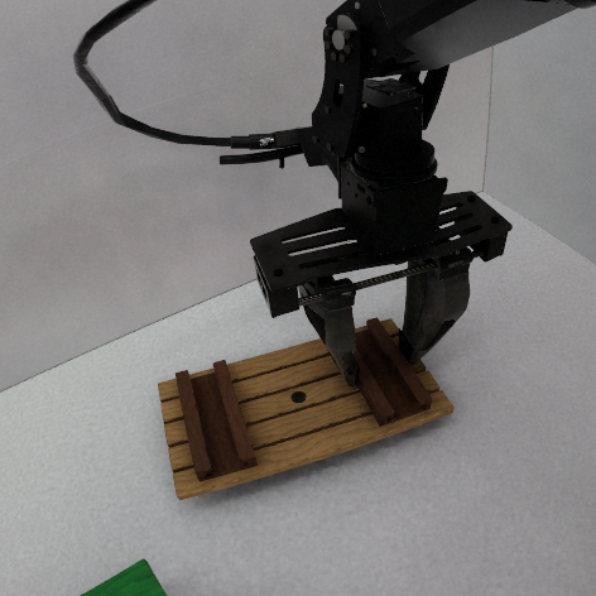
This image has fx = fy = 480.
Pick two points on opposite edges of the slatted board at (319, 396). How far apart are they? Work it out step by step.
True size ≈ 18.8 cm
Edge pixels: (166, 439), (425, 368)
Size in the image = √((425 - 166)² + (439 - 368)²) = 269 px
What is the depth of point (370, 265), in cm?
24.6
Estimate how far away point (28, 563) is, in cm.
27.4
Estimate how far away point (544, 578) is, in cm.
23.6
